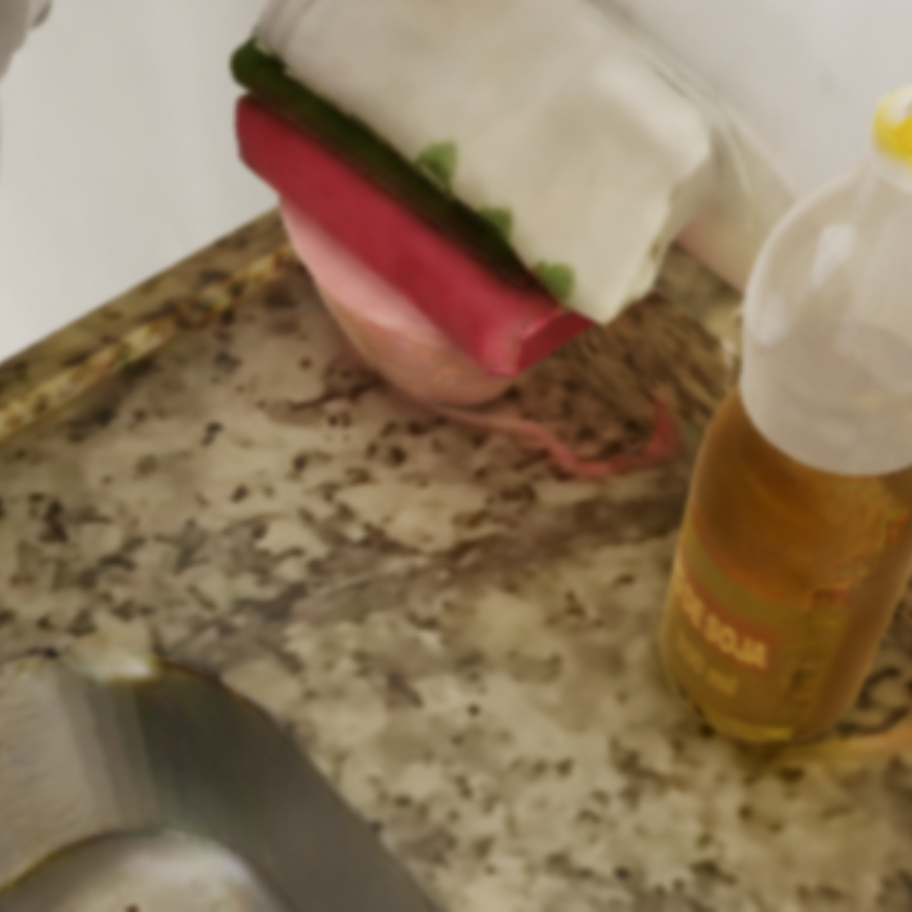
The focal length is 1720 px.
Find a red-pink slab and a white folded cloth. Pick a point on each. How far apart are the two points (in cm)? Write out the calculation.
Red-pink slab: pixel (306, 174), depth ≈ 60.5 cm
White folded cloth: pixel (579, 93), depth ≈ 55.5 cm
Gap across the image ≈ 9.3 cm
Depth gap = 60.5 - 55.5 = 5.0 cm
Distance = sqrt(gap across the image^2 + depth gap^2) = sqrt(9.3^2 + 5.0^2) = 10.6 cm
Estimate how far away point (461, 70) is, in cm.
57.3
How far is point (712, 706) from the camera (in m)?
0.566
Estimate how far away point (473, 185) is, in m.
0.562
